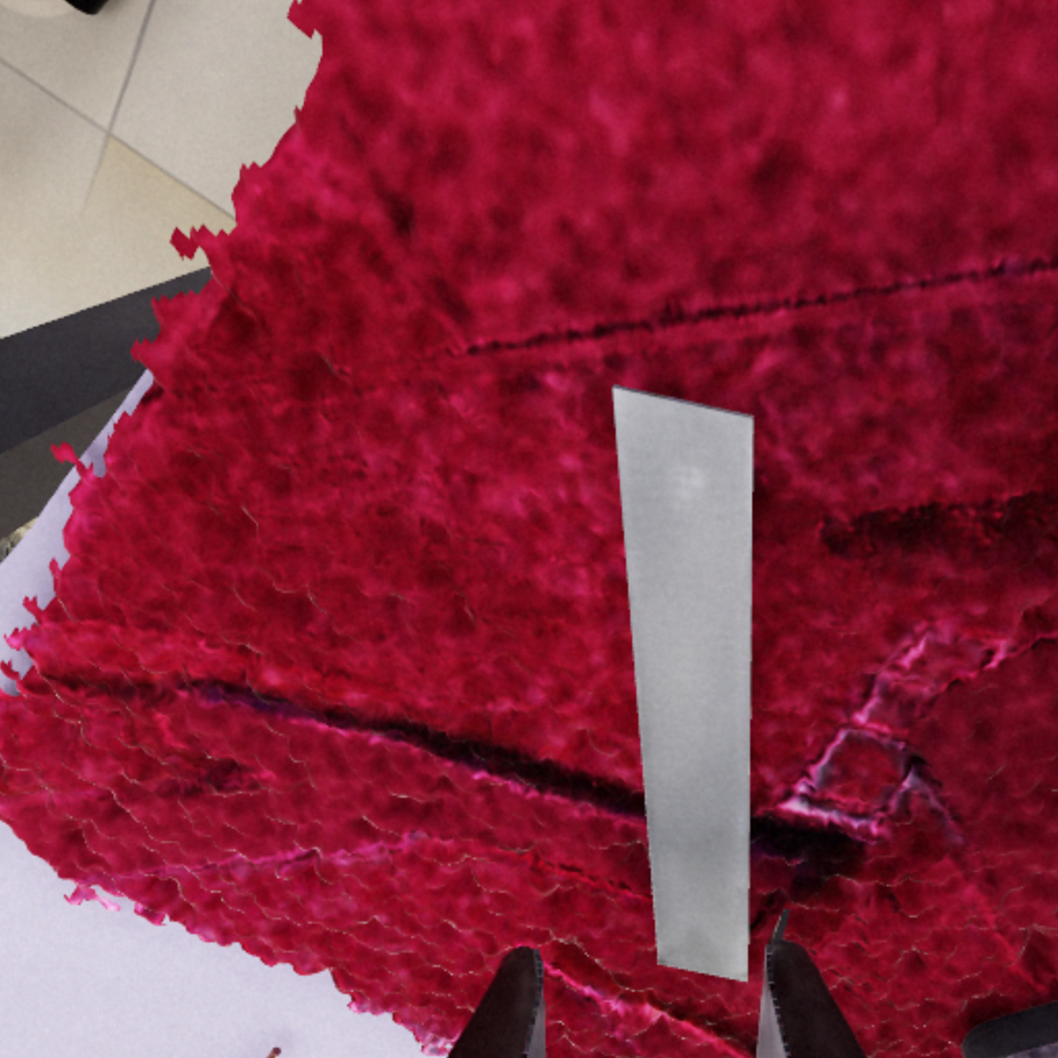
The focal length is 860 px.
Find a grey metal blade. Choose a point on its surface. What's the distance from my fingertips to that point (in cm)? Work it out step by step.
Where the fingertips would meet: at (654, 979), depth ≈ 9.8 cm
Grey metal blade: at (691, 538), depth ≈ 10.7 cm
Forward = object depth − fingertip depth = 10.7 − 9.8 = 0.9 cm
Right of the fingertips ≈ 0.5 cm
Down from the fingertips ≈ -5.1 cm
Total distance = √(forward² + right² + down²) = √(0.9² + 0.5² + (-5.1)²) = 5.2 cm
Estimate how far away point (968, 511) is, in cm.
10.6
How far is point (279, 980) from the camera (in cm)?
16.5
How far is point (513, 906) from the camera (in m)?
0.145
